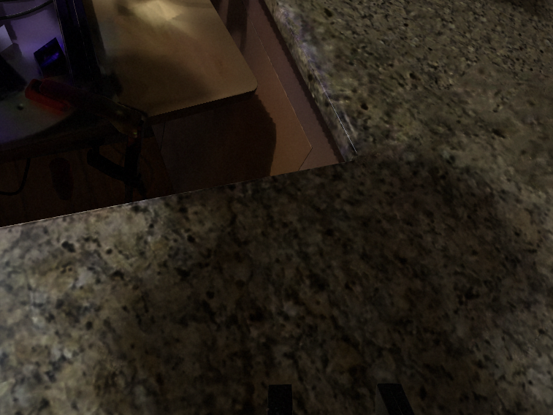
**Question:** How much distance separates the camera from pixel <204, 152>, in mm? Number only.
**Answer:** 939

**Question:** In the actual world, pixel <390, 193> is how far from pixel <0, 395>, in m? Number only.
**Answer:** 0.32

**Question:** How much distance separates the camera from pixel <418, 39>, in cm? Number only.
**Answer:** 55

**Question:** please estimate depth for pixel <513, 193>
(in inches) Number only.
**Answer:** 19

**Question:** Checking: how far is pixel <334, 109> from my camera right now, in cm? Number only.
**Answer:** 47

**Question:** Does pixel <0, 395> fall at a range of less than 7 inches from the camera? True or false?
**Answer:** False.

